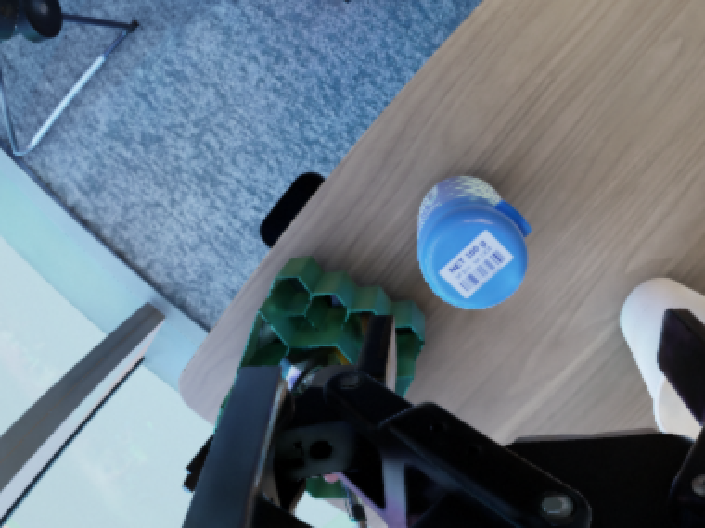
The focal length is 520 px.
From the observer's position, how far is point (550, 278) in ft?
1.130

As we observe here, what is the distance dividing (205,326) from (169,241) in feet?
0.738

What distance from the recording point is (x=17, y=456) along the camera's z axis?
695 mm

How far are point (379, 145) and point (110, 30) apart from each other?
1038mm

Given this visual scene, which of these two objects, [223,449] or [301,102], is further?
[301,102]

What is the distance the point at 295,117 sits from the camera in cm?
106.4

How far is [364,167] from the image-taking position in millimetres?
337

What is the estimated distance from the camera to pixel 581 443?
88 mm

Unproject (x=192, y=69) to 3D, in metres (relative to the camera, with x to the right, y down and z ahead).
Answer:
(-0.360, -0.419, 1.058)

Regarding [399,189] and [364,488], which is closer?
[364,488]

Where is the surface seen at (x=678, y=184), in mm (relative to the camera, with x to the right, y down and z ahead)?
(223, -56, 309)

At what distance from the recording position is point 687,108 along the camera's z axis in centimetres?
29.2

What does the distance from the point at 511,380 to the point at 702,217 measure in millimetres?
189

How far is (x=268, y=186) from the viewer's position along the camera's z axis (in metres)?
1.120

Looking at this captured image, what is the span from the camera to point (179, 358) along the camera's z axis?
50.29 inches

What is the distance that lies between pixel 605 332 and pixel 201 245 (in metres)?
0.997

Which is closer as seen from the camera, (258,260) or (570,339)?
(570,339)
